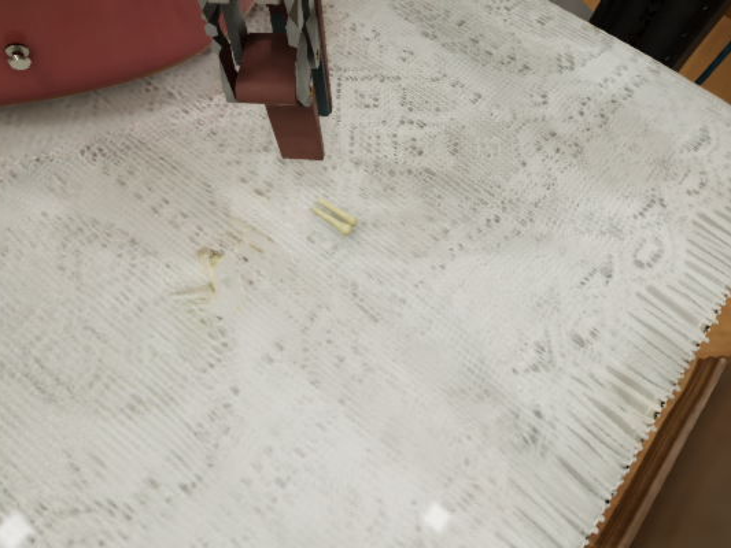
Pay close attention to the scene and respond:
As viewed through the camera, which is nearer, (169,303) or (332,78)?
(169,303)

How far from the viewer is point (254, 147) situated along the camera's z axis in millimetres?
377

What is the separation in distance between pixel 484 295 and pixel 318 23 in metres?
0.185

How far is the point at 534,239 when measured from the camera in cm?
36.9

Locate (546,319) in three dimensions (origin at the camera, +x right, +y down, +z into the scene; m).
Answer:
(0.108, 0.027, 0.346)

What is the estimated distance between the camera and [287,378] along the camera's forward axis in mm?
314

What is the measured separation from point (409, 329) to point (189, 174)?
0.172m

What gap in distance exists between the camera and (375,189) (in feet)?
1.221

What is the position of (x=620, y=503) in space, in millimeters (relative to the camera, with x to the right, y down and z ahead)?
(463, 418, 1060)

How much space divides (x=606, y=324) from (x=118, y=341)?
28.5 cm

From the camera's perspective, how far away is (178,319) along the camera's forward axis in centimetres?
32.1

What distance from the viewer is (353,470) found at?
0.976 ft

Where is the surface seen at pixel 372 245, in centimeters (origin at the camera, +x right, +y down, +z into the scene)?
(0.4, -1.7, 35.4)

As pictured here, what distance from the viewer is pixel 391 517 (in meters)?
0.290

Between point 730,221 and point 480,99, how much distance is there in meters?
0.184

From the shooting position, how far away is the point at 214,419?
0.300 m

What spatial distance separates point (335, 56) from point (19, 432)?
317mm

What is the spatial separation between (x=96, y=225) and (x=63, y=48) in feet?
0.353

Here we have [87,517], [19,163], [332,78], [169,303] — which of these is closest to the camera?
[87,517]

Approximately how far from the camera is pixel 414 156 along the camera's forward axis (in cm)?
38.6

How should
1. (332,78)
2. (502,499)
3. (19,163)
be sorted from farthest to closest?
(332,78)
(19,163)
(502,499)

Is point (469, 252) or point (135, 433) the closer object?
point (135, 433)

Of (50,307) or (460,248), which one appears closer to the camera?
(50,307)
